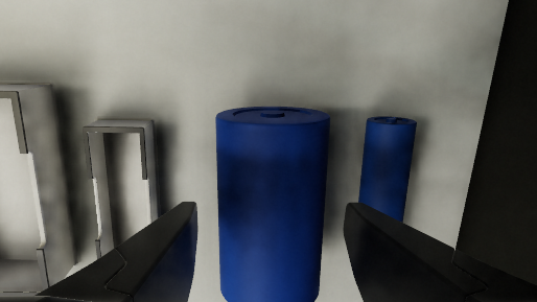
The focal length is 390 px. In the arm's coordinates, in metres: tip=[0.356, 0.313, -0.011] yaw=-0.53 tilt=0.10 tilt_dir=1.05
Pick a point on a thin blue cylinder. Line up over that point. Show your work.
Thin blue cylinder: pixel (389, 164)
Going straight down, the gripper lands at: (265, 190)
Offset right in the image ≈ 0.036 m
Offset up in the image ≈ 0.013 m
Image right, in the arm's axes = (cos(yaw), sin(yaw)) = (cos(-0.53), sin(-0.53)) = (0.863, -0.506)
Image up, in the arm's axes = (-sin(yaw), cos(yaw)) = (0.506, 0.863)
Move = offset right * image right + offset up * image up = 0.036 * (0.863, -0.506) + 0.013 * (0.506, 0.863) = (0.038, -0.007) m
New position = tip + move = (0.356, 0.313) + (0.038, -0.007) = (0.394, 0.306) m
Distance to move = sqrt(0.038^2 + (-0.007)^2) = 0.039 m
Lined up already (within 0.02 m)? 0.039 >= 0.02, so no
